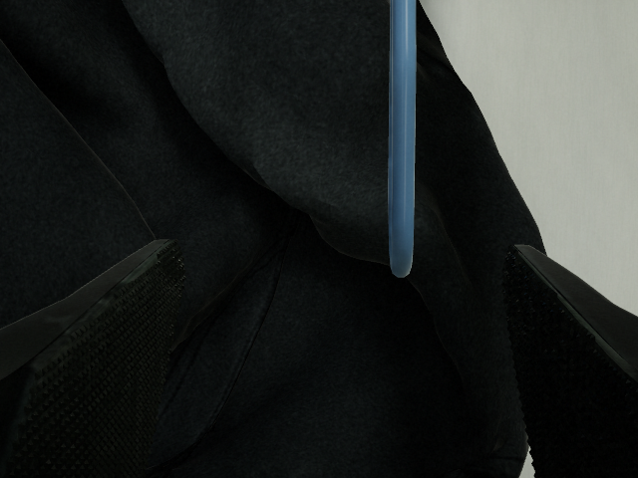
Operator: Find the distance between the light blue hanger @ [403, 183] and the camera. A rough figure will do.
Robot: 13 cm.
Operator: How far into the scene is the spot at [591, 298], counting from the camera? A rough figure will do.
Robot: 11 cm.
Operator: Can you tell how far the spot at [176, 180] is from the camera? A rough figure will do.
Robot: 34 cm.
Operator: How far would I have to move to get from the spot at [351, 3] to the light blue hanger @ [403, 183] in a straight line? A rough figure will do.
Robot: 19 cm.
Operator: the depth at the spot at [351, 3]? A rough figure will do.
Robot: 30 cm.
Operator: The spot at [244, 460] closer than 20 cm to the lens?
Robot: No.
